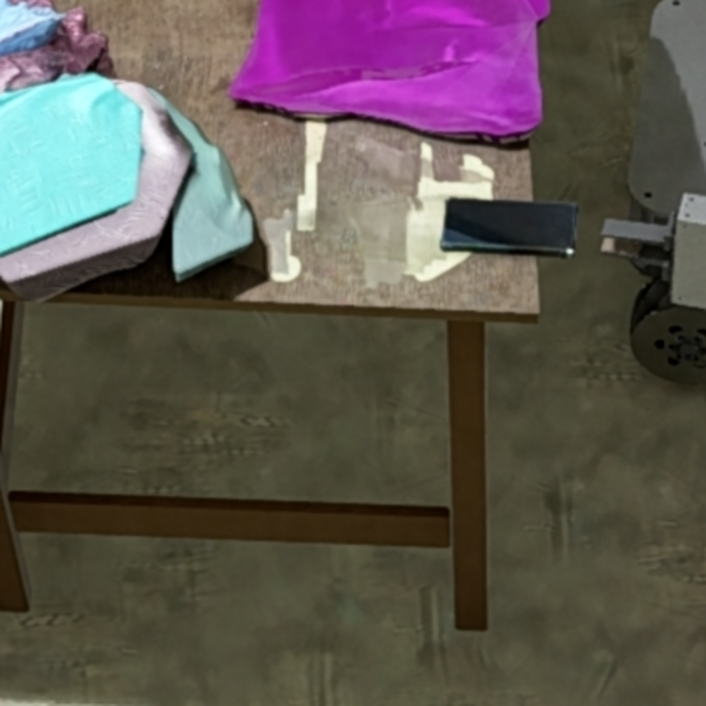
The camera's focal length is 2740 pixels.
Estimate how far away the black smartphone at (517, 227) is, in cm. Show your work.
Physical size ≈ 16.1 cm
Edge pixels: (443, 223), (576, 231)
Size in pixels = √((576 - 443)² + (231 - 223)²) = 133 px
Distance = focal length × physical size / size in pixels = 2740 × 16.1 / 133 = 331.7 cm
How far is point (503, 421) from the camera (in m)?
4.188
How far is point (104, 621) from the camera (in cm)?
398.7
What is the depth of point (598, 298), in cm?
433.5
